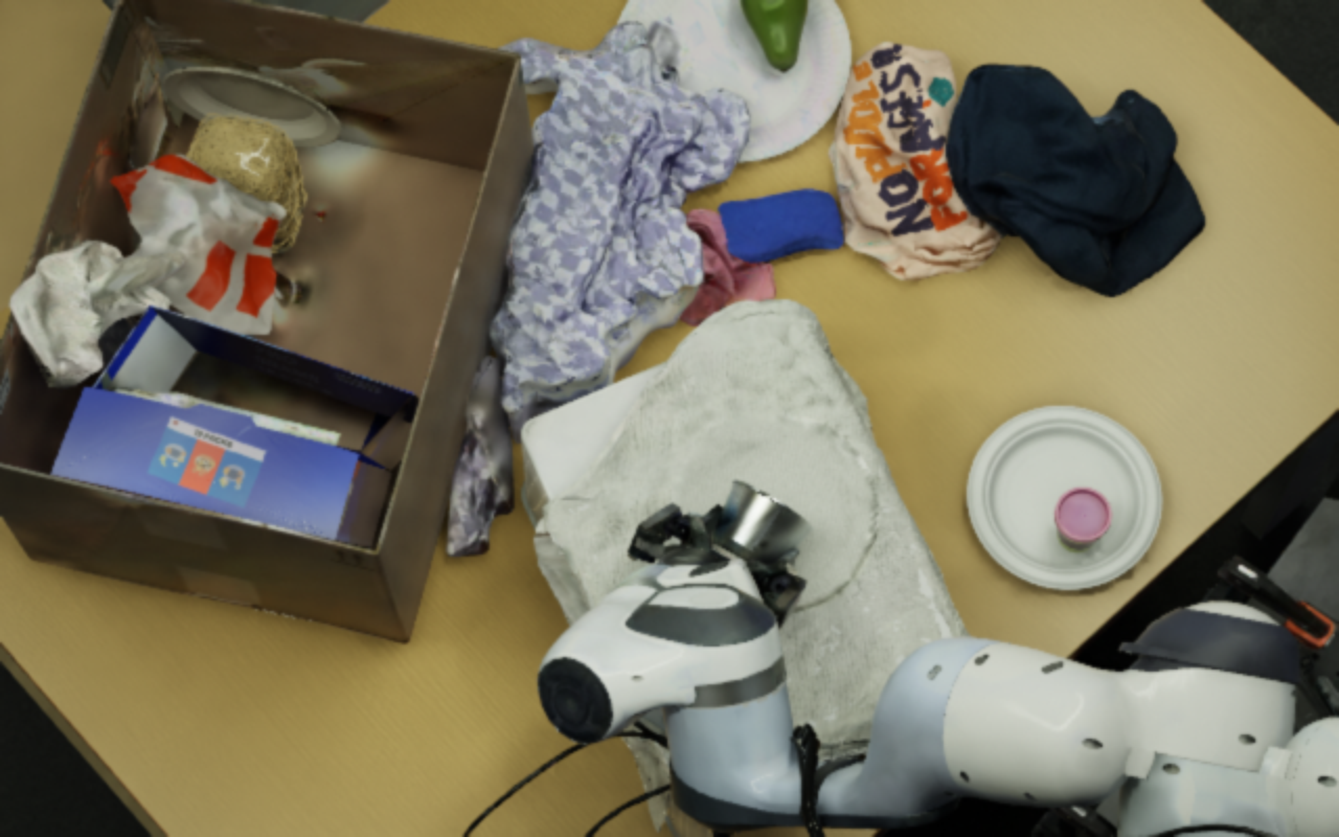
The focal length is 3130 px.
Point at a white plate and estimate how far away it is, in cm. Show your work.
Position in the image: (1005, 467)
Endpoints: (966, 498), (1161, 498)
Size in pixels = 1161 − 966 = 195 px
True size ≈ 17.5 cm
Distance = focal length × true size / size in pixels = 3130 × 17.5 / 195 = 280.9 cm
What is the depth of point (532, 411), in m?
2.847
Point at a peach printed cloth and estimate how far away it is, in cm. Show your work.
Position in the image: (890, 168)
Endpoints: (870, 50), (933, 275)
Size in pixels = √((933 − 870)² + (275 − 50)²) = 234 px
True size ≈ 22.1 cm
Distance = focal length × true size / size in pixels = 3130 × 22.1 / 234 = 295.6 cm
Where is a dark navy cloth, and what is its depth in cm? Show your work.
Position in the image: (1009, 120)
Endpoints: (960, 93), (1188, 242)
Size in pixels = √((1188 − 960)² + (242 − 93)²) = 272 px
True size ≈ 25.6 cm
Distance = focal length × true size / size in pixels = 3130 × 25.6 / 272 = 294.6 cm
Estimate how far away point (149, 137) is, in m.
2.854
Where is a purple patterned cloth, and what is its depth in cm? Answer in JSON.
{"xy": [568, 329], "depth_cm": 280.1}
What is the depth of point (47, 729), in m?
3.541
